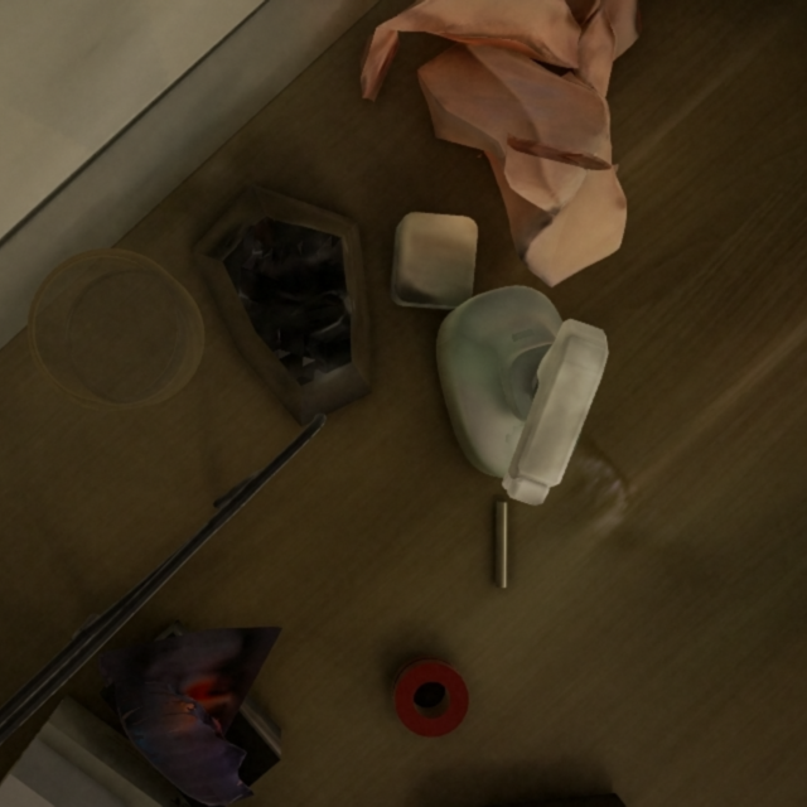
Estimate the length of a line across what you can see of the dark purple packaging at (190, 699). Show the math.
Real size ~ 10.0 cm
Opposite edges: (190, 632), (190, 796)
Size in the image = 796 - 632 = 164 px
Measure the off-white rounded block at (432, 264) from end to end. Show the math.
Real size ~ 5.8 cm
Opposite edges: (429, 307), (437, 214)
Size in the image = sqrt((437 - 429)**2 + (307 - 214)**2) = 93 px
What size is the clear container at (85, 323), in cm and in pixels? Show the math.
Real size ~ 9.0 cm
Opposite edges: (116, 248), (116, 410)
Size in the image = 410 - 248 = 162 px
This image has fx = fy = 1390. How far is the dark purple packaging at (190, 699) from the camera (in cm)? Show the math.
Depth = focal length * real size / size in the image = 1390 * 10.0 / 164 = 84.8 cm
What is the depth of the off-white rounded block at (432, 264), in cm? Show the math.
Depth = focal length * real size / size in the image = 1390 * 5.8 / 93 = 86.7 cm
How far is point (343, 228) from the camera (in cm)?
87.3
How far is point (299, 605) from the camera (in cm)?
91.9
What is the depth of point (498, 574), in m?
0.916
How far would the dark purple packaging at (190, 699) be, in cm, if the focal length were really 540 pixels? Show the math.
Depth = focal length * real size / size in the image = 540 * 10.0 / 164 = 32.9 cm
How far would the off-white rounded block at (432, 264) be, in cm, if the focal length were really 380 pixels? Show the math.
Depth = focal length * real size / size in the image = 380 * 5.8 / 93 = 23.7 cm
